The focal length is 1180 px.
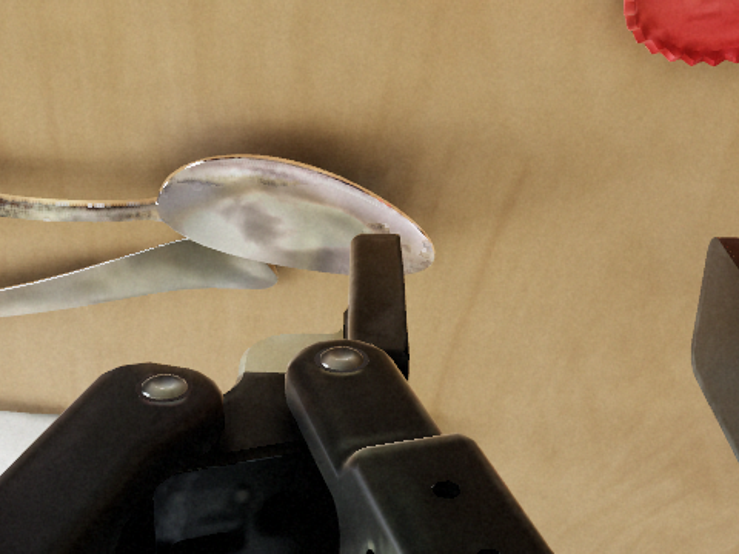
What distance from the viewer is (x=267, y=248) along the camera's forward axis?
0.297 metres

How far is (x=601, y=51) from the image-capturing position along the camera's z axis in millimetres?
233

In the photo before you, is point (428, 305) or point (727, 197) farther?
point (428, 305)

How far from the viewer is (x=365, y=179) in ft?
0.919

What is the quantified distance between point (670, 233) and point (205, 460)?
19.2 centimetres

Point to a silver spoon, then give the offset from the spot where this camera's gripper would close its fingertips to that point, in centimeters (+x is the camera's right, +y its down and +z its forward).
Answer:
(302, 211), offset (-4.2, -1.8, 11.5)

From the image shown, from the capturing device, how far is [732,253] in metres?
0.160

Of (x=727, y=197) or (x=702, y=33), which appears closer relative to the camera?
(x=702, y=33)

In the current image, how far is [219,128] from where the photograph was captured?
0.882ft

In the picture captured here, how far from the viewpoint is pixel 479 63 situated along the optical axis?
24.0 centimetres

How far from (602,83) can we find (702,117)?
0.024 meters

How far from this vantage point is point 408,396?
119 millimetres

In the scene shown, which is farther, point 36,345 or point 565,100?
point 36,345

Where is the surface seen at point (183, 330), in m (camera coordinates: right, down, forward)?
(-0.057, 0.016, 0.361)

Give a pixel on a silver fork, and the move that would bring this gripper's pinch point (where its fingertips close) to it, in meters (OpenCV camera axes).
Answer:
(147,265), offset (-0.087, -0.005, 0.149)

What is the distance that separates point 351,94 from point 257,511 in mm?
146

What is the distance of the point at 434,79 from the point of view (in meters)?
0.246

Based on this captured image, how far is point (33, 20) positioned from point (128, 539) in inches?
5.99

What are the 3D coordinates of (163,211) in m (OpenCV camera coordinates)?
(-0.049, -0.016, 0.282)
